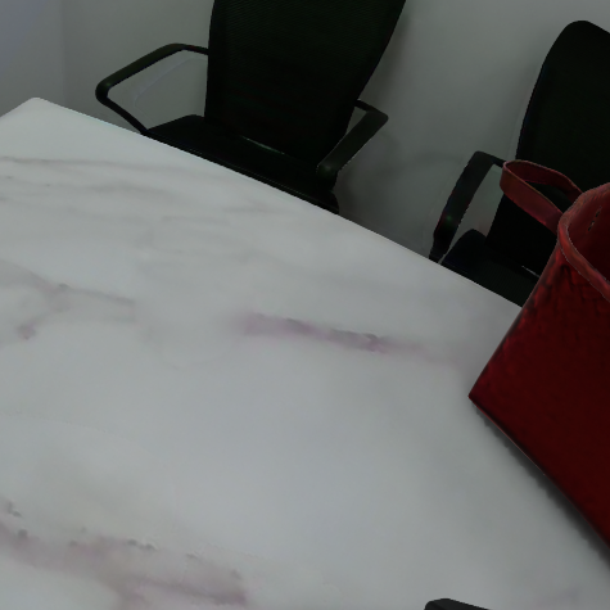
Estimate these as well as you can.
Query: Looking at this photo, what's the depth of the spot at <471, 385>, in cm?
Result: Roughly 44.5 centimeters from the viewpoint.
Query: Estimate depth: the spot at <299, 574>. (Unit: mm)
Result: Somewhere near 295 millimeters.
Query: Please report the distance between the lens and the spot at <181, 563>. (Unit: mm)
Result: Somewhere near 280 millimeters.
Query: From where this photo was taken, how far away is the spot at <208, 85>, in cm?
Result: Approximately 112.2 centimeters.
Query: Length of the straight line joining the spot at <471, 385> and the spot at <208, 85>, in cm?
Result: I get 99.0 centimeters.
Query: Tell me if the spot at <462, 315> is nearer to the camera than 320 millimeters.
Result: no
